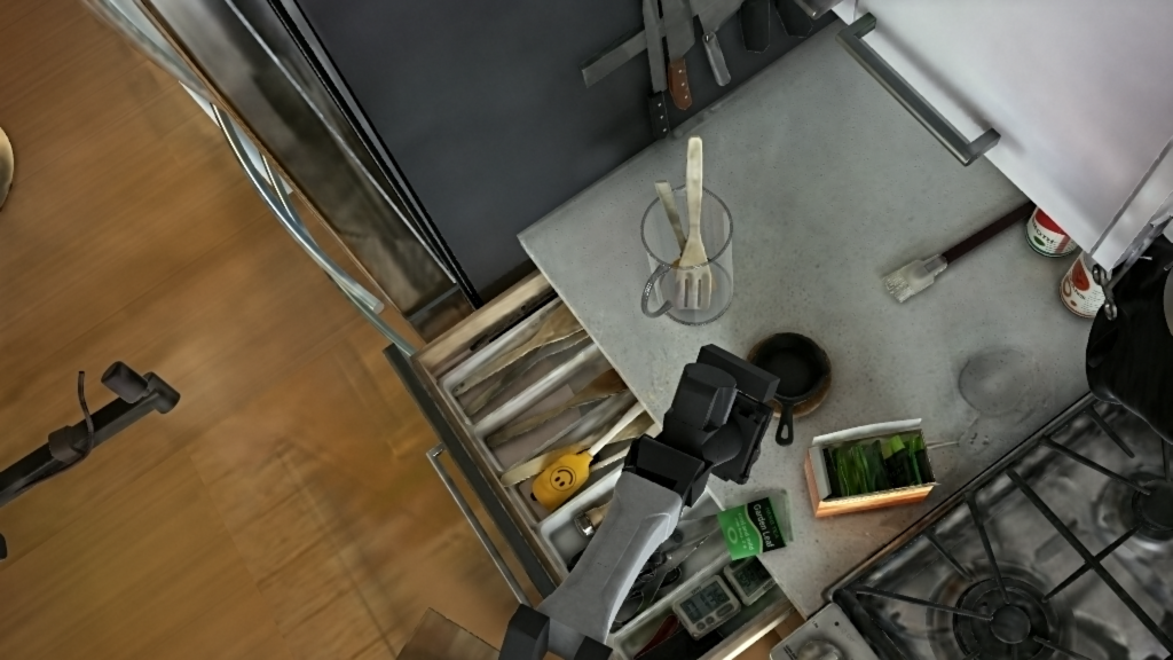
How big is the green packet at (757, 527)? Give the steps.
Actual size ≈ 7.0 cm
Edges: (725, 537), (777, 521)
Apparent size = √((777 − 725)² + (537 − 521)²) = 54 px
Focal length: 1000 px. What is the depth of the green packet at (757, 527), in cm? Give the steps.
Depth = focal length × actual size ÷ apparent size = 1000 × 7.0 ÷ 54 = 129.6 cm
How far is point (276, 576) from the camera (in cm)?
229.7
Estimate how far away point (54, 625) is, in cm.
233.7
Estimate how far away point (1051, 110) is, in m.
0.77
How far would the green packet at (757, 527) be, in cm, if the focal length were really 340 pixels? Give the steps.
Depth = focal length × actual size ÷ apparent size = 340 × 7.0 ÷ 54 = 44.1 cm
